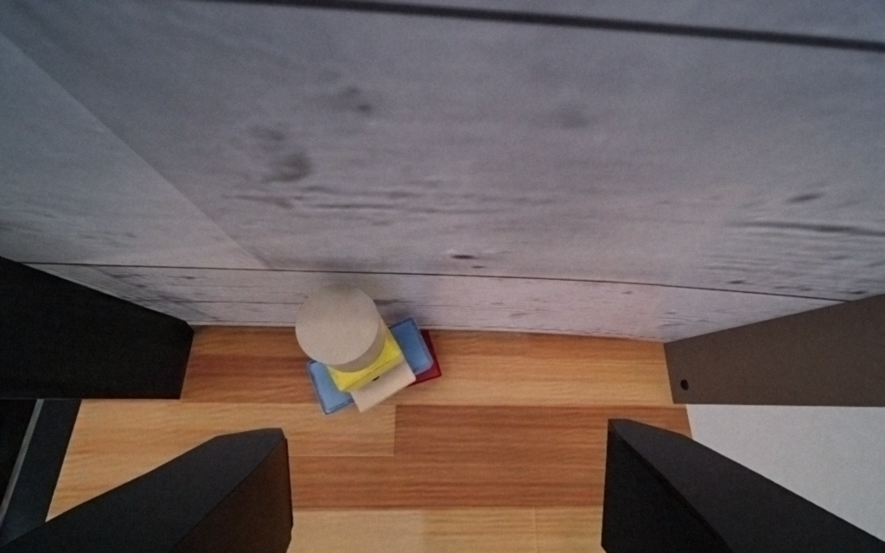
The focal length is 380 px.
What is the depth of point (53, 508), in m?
0.22
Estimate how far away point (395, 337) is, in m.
0.20
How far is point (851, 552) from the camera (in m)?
0.04
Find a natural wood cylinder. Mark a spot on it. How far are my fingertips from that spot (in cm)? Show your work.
Where the fingertips would meet: pixel (447, 474), depth: about 6.7 cm
Natural wood cylinder: pixel (343, 324), depth: about 12.8 cm
Ahead = object depth - fingertip depth = 12.8 - 6.7 = 6.1 cm
Right of the fingertips: about -3.4 cm
Down from the fingertips: about -1.9 cm
Distance = sqrt(ahead^2 + right^2 + down^2) = sqrt(6.1^2 + (-3.4)^2 + (-1.9)^2) = 7.2 cm
